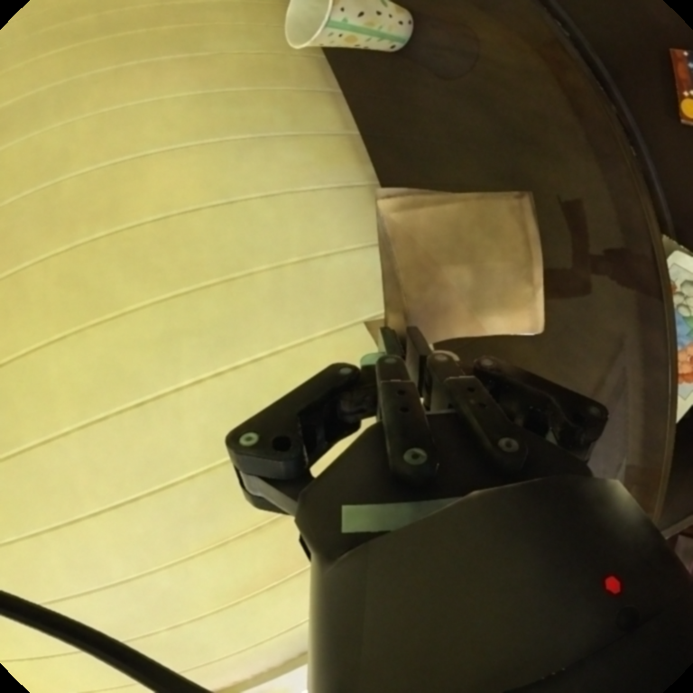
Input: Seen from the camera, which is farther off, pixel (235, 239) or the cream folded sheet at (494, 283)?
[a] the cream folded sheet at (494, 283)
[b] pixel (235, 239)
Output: [b]
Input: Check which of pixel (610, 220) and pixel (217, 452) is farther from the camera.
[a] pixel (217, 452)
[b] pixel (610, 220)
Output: [a]
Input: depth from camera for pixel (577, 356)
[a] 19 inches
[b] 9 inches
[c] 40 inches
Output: [b]
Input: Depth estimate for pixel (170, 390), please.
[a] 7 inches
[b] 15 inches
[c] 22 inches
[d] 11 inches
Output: [d]
